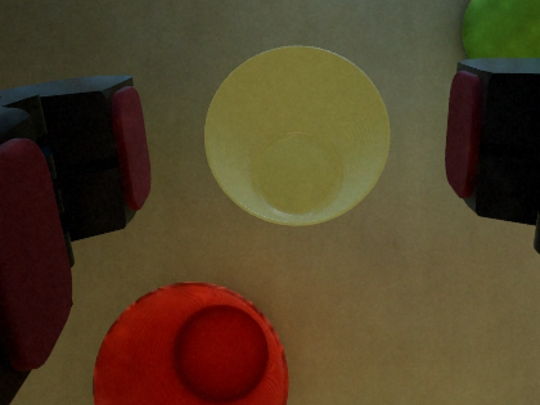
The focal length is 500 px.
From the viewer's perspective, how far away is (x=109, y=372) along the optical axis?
0.665ft

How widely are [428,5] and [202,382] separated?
0.254 m

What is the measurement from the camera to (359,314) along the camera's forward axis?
27.2cm

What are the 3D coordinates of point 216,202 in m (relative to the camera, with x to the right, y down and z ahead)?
(-0.031, 0.000, 0.286)

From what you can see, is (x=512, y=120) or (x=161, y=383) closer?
(x=512, y=120)

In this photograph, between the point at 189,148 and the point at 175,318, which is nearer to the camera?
the point at 175,318

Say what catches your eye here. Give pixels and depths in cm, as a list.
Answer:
- yellow plastic cup (295, 121): 27.5 cm
- red-orange plastic cup (232, 397): 26.5 cm

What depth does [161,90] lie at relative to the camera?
11.78 inches

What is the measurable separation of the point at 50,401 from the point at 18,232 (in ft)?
0.788

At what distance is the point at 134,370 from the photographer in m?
0.223

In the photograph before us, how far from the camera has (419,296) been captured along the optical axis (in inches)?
10.71

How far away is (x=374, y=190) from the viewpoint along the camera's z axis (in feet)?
0.927

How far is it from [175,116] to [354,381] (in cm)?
18.2

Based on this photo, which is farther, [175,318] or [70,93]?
[175,318]

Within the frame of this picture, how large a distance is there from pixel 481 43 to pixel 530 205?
7.15 inches

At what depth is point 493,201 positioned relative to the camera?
5.15 inches

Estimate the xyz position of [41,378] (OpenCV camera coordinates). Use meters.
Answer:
(-0.127, 0.098, 0.276)

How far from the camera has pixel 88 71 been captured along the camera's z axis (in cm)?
30.4
